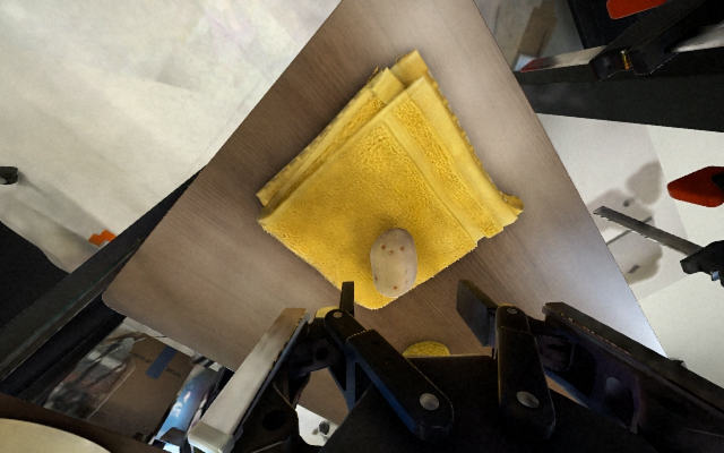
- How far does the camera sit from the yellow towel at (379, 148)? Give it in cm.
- About 19.8 cm from the camera.
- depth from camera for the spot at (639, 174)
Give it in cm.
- Its depth is about 97.4 cm.
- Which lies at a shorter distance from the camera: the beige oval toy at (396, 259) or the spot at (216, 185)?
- The beige oval toy at (396, 259), by the look of it.
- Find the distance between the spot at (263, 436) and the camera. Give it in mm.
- That's 61 mm.
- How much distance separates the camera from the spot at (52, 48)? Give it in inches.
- About 29.8 in.
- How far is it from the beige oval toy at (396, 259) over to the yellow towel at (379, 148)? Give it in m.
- About 0.086 m apart.
